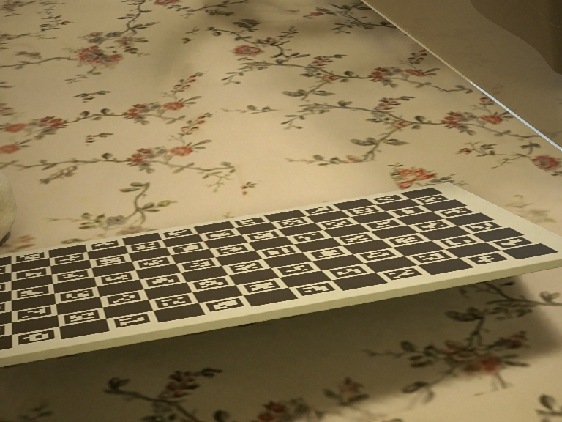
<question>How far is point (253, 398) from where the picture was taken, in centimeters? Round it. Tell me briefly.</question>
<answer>The depth of point (253, 398) is 58 cm.</answer>
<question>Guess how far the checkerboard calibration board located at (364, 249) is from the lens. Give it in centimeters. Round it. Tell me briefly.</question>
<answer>In camera coordinates, the checkerboard calibration board located at (364, 249) has a depth of 62 cm.</answer>
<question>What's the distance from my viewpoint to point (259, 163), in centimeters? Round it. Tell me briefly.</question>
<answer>The distance from the camera to point (259, 163) is 81 cm.</answer>
